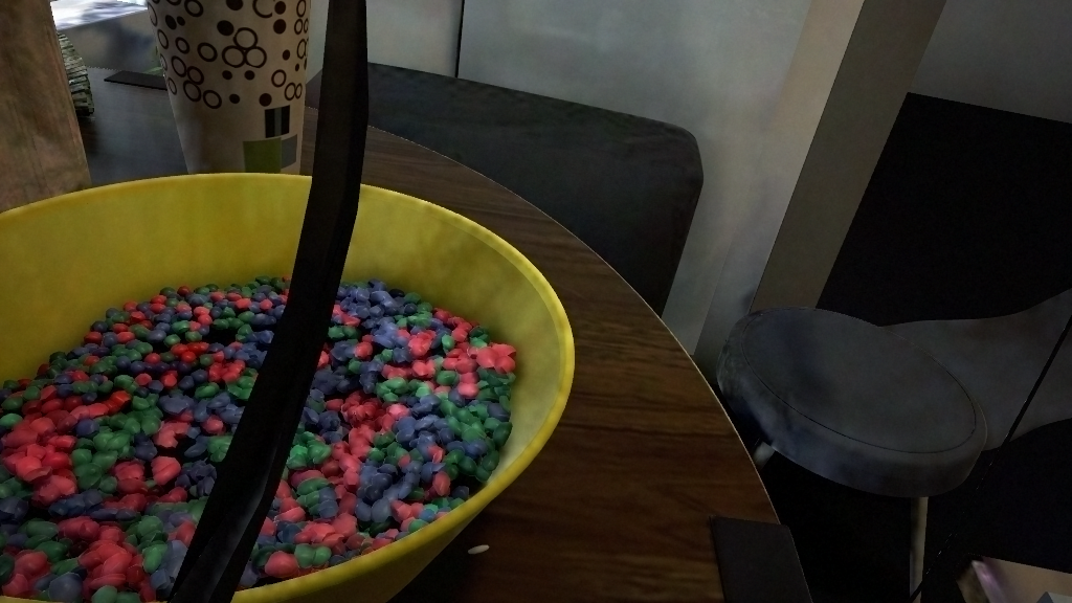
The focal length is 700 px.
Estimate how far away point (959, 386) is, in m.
1.422
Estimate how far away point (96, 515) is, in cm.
17.4
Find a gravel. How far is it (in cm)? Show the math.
Position in the image: (477, 356)
Endpoints: (373, 391), (511, 358)
Span in the image = sqrt((511 - 373)^2 + (391 - 358)^2) = 142 px
Real span ≈ 4.4 cm
Distance = focal length * real span / span in the image = 700 * 4.4 / 142 = 21.7 cm
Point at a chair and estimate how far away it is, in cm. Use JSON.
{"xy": [880, 411], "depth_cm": 130.6}
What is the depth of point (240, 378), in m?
0.222
